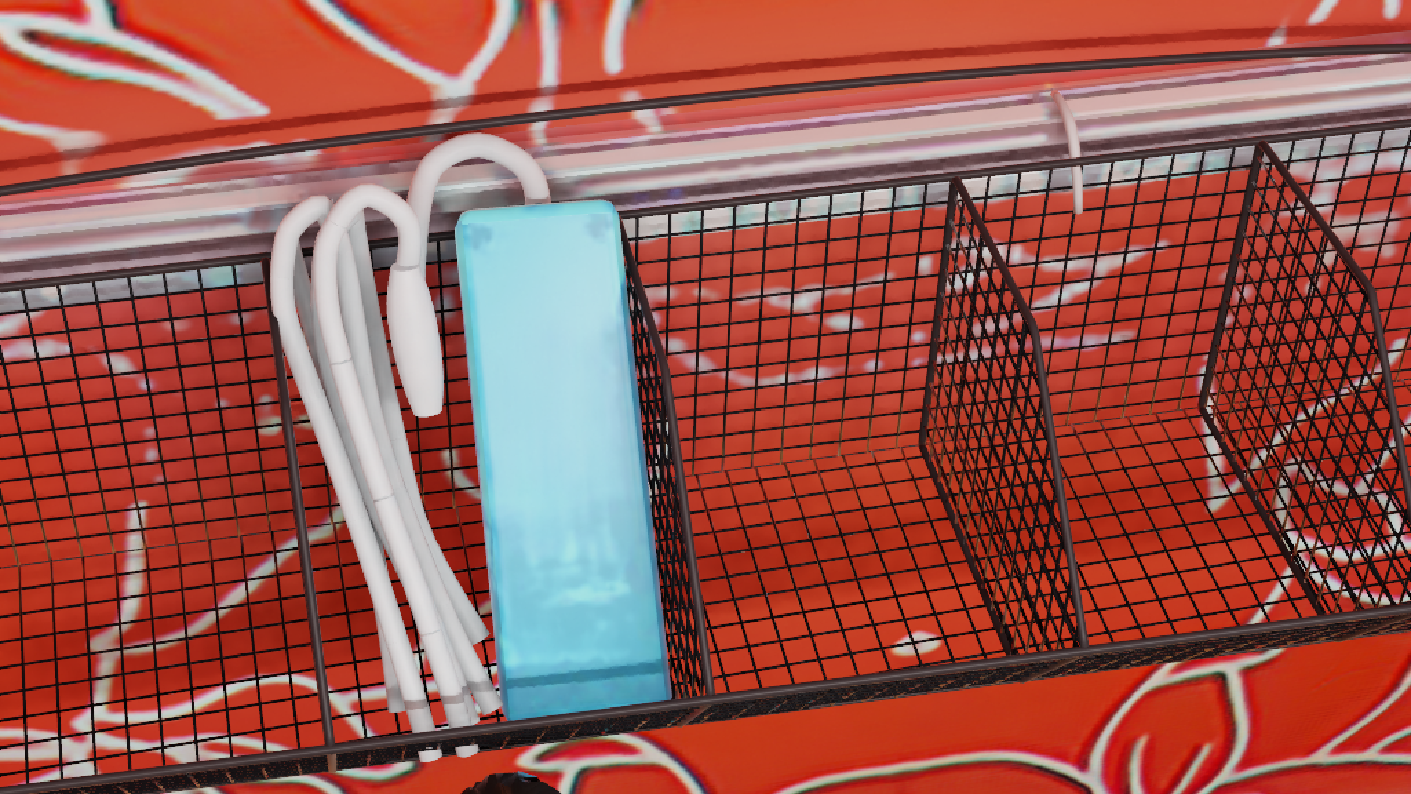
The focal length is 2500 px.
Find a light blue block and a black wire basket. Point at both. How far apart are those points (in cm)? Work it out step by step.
Light blue block: at (550, 430), depth ≈ 75.2 cm
Black wire basket: at (1100, 655), depth ≈ 74.1 cm
Offset across the image ≈ 17.7 cm
Depth offset = 75.2 - 74.1 = 1.1 cm
Straight-line distance = √(offset across the image² + depth offset²) = √(17.7² + 1.1²) = 17.7 cm
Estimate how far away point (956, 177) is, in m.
0.791
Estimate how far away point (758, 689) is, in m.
0.716
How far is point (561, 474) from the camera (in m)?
0.754
